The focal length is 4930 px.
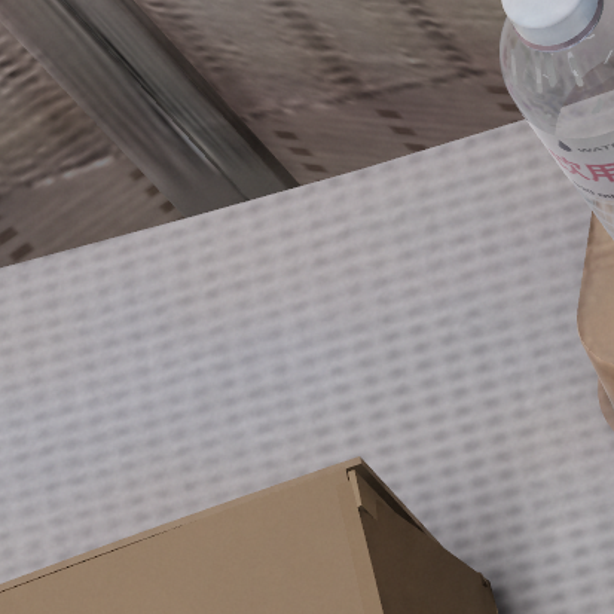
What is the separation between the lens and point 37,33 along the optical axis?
2.177m

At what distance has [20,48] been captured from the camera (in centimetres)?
218.5

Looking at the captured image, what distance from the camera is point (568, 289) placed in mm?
1884

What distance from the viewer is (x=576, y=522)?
183.8cm

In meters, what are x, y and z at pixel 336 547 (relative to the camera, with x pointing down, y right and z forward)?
(0.085, 0.010, 1.729)

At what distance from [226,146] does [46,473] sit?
36.6 centimetres

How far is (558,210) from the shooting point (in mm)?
1901

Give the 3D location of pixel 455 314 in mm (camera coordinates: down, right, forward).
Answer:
(3, 57, 1899)

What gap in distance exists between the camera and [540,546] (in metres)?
1.840

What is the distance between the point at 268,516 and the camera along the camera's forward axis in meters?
1.745

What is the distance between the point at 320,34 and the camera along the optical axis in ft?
7.021

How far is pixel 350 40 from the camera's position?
213.7 centimetres

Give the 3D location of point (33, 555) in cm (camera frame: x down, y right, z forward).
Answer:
(9.7, -10.7, 193.0)
